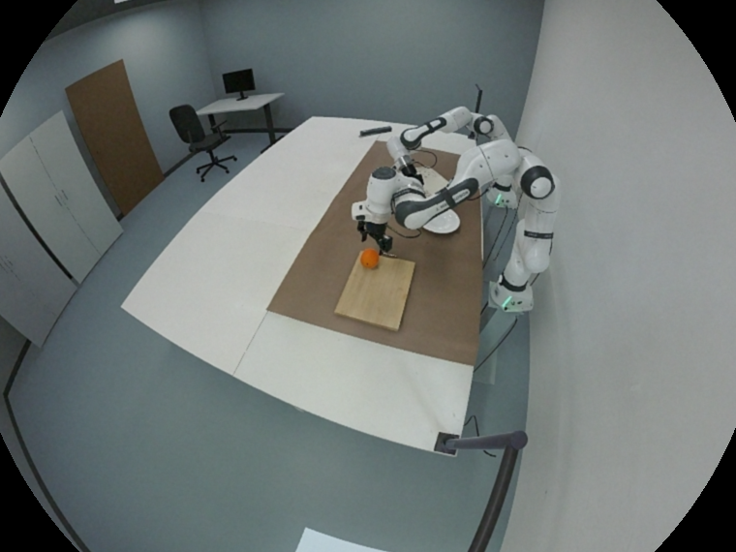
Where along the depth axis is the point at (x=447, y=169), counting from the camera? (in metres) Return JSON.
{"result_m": 1.68}
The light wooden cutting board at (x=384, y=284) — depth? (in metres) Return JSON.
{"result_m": 1.06}
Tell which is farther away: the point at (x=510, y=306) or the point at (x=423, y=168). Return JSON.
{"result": "point at (x=423, y=168)"}
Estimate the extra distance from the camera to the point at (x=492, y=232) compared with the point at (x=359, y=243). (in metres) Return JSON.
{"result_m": 0.60}
